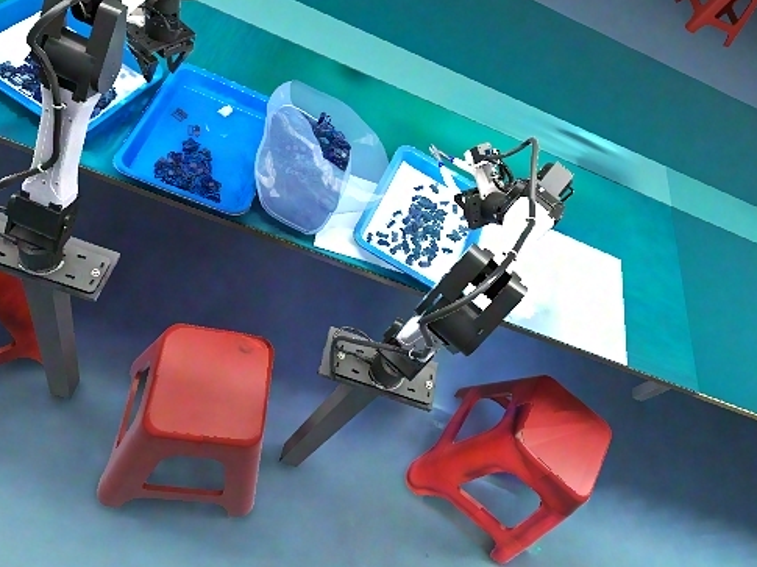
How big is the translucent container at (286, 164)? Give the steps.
True span ≈ 27.9 cm
Opposite edges: (262, 137), (383, 197)
Apparent span = √((383 − 262)² + (197 − 137)²) = 135 px
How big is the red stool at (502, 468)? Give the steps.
True span ≈ 45.3 cm
Opposite edges: (466, 513), (568, 390)
Apparent span = √((568 − 466)² + (513 − 390)²) = 160 px
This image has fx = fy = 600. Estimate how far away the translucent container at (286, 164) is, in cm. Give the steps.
Depth = focal length × true span / apparent span = 600 × 27.9 / 135 = 124.0 cm
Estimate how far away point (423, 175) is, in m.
1.41
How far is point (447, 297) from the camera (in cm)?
75.6
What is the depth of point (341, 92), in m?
1.48
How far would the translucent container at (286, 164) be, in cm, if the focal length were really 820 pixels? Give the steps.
Depth = focal length × true span / apparent span = 820 × 27.9 / 135 = 169.5 cm
